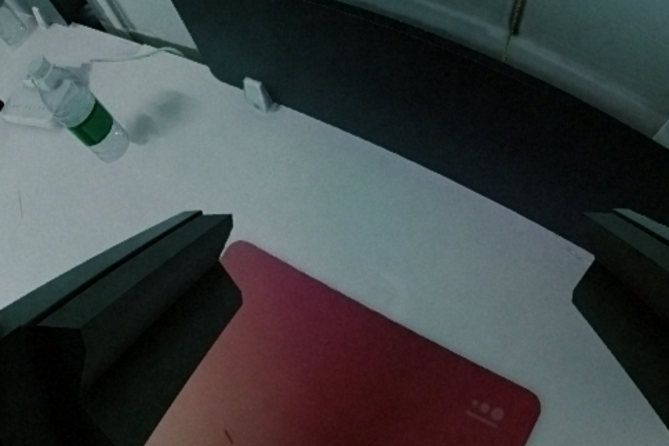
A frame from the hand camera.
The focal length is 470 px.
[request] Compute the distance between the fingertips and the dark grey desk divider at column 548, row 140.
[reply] roughly 355 mm
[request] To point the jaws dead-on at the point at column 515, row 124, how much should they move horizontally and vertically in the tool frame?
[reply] That's 106 mm right and 17 mm up.
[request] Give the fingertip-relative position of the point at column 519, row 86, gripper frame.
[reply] I'd say 98 mm right, 52 mm up and 294 mm forward.
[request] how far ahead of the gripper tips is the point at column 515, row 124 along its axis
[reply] 339 mm or so.
